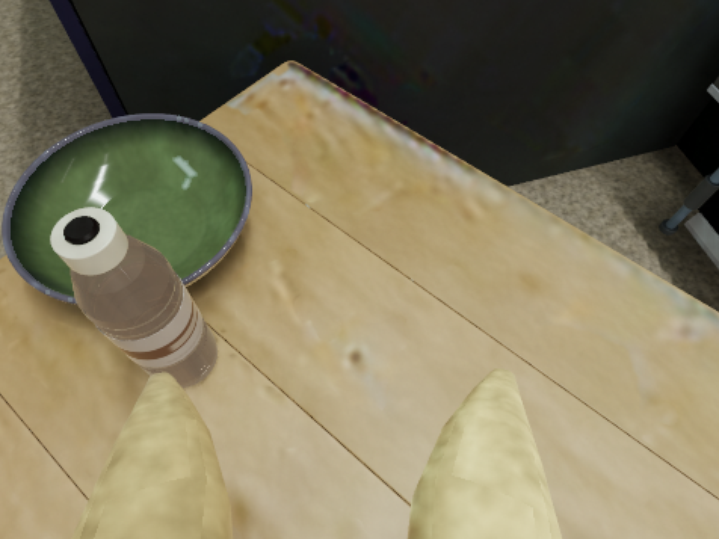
Prompt: How far from the tips of my gripper is the spot at pixel (18, 500)?
Response: 31.0 centimetres

Prompt: Lateral offset direction of the spot at pixel (657, 529) relative to the TCP: left or right?
Response: right

Prompt: In the wrist cam, what up/down offset separates the end effector's pointing axis from the spot at pixel (657, 529)?
Response: 17.6 centimetres down

Prompt: Sideways, where's the spot at pixel (659, 473) compared to the fingertips?
Response: 23.7 centimetres to the right

